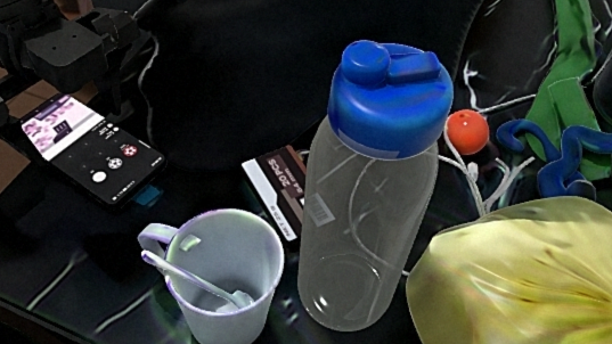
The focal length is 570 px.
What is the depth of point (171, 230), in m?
0.42
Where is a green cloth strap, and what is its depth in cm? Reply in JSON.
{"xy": [572, 57], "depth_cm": 67.2}
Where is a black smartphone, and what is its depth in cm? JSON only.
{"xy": [99, 166], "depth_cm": 55.0}
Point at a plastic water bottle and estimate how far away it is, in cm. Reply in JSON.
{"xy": [344, 252], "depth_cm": 35.7}
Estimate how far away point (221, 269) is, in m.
0.47
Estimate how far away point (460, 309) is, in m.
0.41
